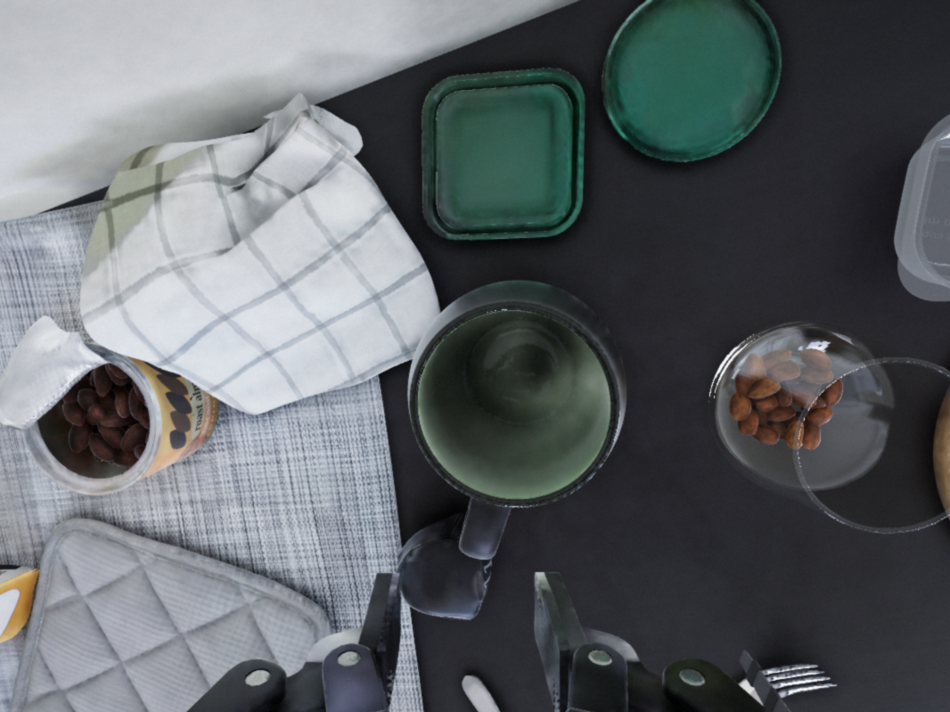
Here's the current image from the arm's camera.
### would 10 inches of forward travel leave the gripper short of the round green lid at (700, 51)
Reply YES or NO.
NO

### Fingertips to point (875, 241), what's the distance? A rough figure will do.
29 centimeters

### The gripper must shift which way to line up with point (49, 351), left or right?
left

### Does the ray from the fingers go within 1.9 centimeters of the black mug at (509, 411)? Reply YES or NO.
NO

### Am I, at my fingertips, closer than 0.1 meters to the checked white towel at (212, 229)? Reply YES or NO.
NO

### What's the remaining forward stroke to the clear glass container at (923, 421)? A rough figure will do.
9 centimeters

